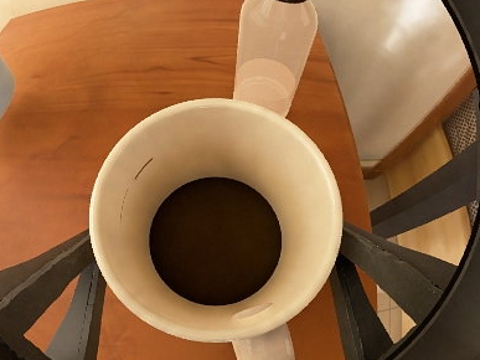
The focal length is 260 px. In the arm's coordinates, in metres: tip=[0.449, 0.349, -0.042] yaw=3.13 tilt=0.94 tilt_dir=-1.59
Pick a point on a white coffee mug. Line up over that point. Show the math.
White coffee mug: at (236, 267)
Going straight down, the gripper lands at: (216, 250)
Error right in the image ≈ 0.009 m
Error up in the image ≈ -0.010 m
Image right, in the arm's axes = (cos(yaw), sin(yaw)) = (cos(3.13), sin(3.13)) = (-1.000, 0.012)
Image up, in the arm's axes = (-sin(yaw), cos(yaw)) = (-0.012, -1.000)
Move = error right * image right + error up * image up = 0.009 * (-1.000, 0.012) + (-0.010) * (-0.012, -1.000) = (-0.009, 0.010) m
Target = tip + move = (0.449, 0.349) + (-0.009, 0.010) = (0.440, 0.359) m
Length of the move = sqrt((-0.009)^2 + 0.010^2) = 0.013 m
Lined up before moving (within 0.02 m)? 0.013 < 0.02, so yes
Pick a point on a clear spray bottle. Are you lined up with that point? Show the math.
Clear spray bottle: at (274, 30)
Going straight down, the gripper lands at: (216, 250)
Error right in the image ≈ 0.034 m
Error up in the image ≈ 0.103 m
Image right, in the arm's axes = (cos(yaw), sin(yaw)) = (cos(3.13), sin(3.13)) = (-1.000, 0.012)
Image up, in the arm's axes = (-sin(yaw), cos(yaw)) = (-0.012, -1.000)
Move = error right * image right + error up * image up = 0.034 * (-1.000, 0.012) + 0.103 * (-0.012, -1.000) = (-0.035, -0.103) m
Target = tip + move = (0.449, 0.349) + (-0.035, -0.103) = (0.414, 0.246) m
Length of the move = sqrt((-0.035)^2 + (-0.103)^2) = 0.109 m
Lined up (within 0.02 m)? 0.109 >= 0.02, so no
